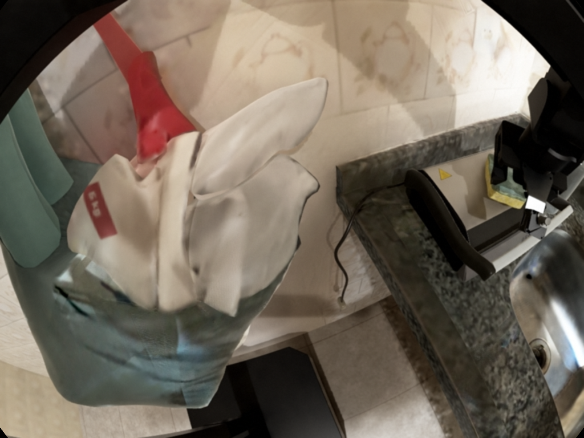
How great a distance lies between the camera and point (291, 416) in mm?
753

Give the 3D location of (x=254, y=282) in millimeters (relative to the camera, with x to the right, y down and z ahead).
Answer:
(-32, 54, 205)

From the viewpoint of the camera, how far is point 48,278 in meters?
0.15

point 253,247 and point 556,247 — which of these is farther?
point 556,247

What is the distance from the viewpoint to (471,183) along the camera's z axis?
12.01 inches

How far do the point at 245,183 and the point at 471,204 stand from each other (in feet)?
1.00

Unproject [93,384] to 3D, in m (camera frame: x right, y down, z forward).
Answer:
(-0.230, 0.192, 0.175)

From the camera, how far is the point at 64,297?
0.16 m

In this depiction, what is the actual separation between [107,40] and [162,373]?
36.9 centimetres

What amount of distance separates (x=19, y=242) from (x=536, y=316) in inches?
34.97

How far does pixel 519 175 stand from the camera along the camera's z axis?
194 millimetres

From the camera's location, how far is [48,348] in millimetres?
153

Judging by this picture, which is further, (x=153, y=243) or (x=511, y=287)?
(x=511, y=287)

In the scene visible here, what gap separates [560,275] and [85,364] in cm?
86.7

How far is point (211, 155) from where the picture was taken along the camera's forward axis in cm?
18.1

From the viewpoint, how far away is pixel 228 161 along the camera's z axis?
0.18 meters

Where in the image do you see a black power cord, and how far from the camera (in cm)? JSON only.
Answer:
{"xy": [342, 304], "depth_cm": 66.7}

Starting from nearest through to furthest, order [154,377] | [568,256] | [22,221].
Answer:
[22,221]
[154,377]
[568,256]
